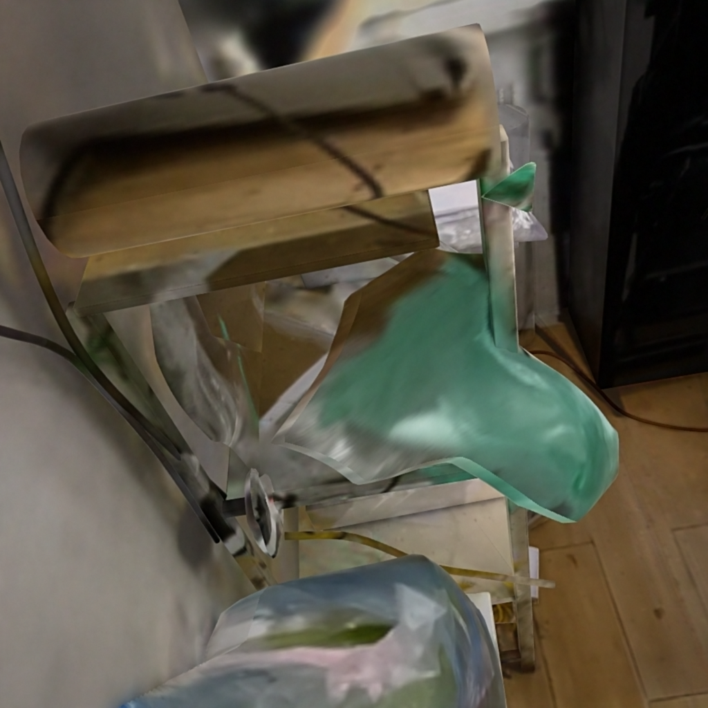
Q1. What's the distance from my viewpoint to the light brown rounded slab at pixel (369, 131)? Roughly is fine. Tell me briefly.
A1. Around 46 cm.

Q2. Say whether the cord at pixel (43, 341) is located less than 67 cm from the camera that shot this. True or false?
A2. true

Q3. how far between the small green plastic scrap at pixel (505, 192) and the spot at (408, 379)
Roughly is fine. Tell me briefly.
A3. I'd say 20 cm.

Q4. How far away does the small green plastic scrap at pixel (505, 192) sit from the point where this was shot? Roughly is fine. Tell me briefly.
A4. The depth is 50 cm.

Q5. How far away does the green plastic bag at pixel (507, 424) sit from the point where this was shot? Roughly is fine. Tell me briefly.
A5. Close to 64 cm.

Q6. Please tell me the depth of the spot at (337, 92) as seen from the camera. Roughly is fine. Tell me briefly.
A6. About 46 cm.

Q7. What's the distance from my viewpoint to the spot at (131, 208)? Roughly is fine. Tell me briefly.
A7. It's about 49 cm away.

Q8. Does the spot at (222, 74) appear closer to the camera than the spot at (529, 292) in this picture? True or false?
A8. true

